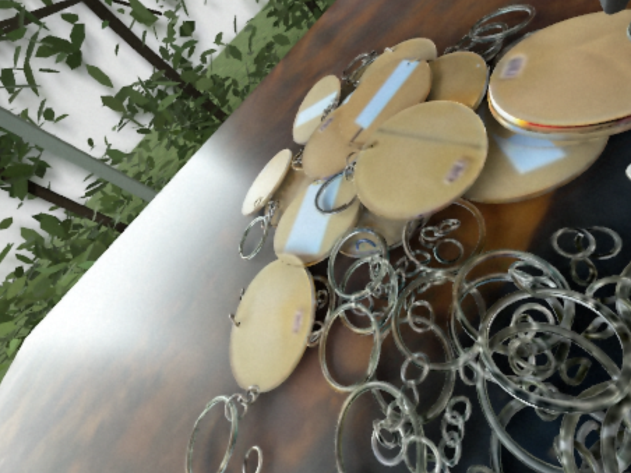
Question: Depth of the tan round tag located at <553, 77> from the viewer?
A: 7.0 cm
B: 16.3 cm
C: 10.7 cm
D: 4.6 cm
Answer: A

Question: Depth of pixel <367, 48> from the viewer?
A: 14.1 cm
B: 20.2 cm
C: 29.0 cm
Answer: B

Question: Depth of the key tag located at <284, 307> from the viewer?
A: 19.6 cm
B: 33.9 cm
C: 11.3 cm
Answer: C

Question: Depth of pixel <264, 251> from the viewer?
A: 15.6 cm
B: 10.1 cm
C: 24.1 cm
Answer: A

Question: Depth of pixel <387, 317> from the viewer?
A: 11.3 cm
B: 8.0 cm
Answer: B

